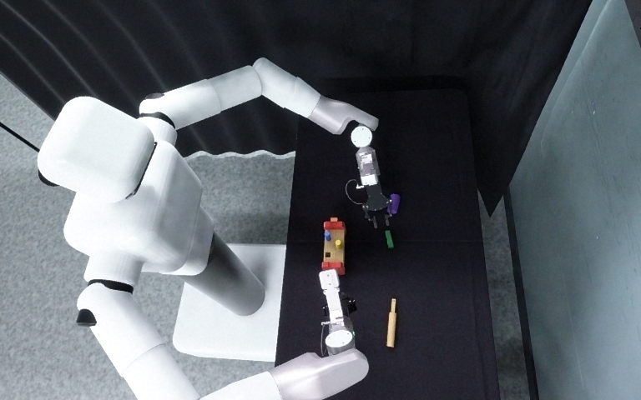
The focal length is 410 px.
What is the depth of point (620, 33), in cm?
101.2
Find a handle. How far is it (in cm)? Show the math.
Position in the image: (391, 322)
Edges: (390, 346), (393, 299)
Span in pixels = sqrt((393 - 390)^2 + (346 - 299)^2) = 47 px
Actual span: about 12.9 cm
Distance = focal length * actual span / span in pixels = 410 * 12.9 / 47 = 112.5 cm
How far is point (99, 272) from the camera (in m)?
0.78
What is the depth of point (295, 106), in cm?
111.5
